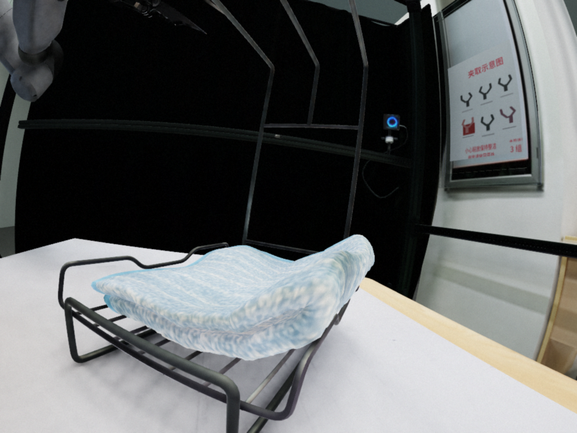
distance camera to the black wire rack near (209, 376)	79 millimeters.
distance camera to the spot at pixel (82, 391)	97 millimeters.
distance camera to the spot at pixel (174, 340)	114 millimeters.
distance camera to the spot at pixel (41, 269)	240 millimeters.
distance camera to the spot at pixel (137, 295)	115 millimeters.
